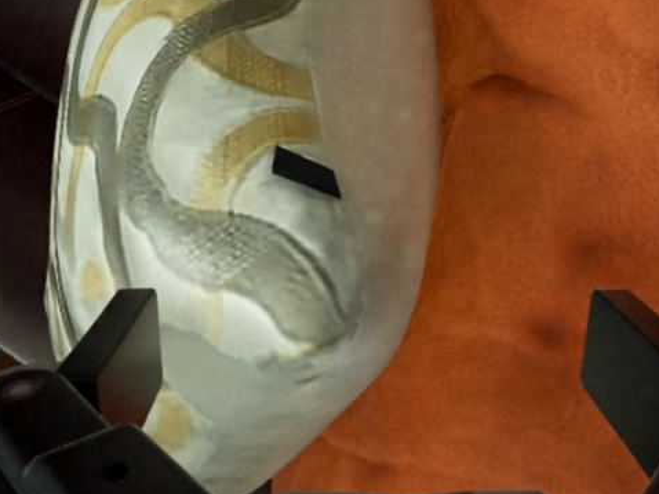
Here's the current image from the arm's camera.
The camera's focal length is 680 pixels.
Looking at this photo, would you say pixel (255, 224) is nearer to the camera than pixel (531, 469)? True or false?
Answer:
True
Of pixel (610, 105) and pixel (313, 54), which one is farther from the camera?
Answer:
Pixel (610, 105)
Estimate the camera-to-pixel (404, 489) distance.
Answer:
404 mm
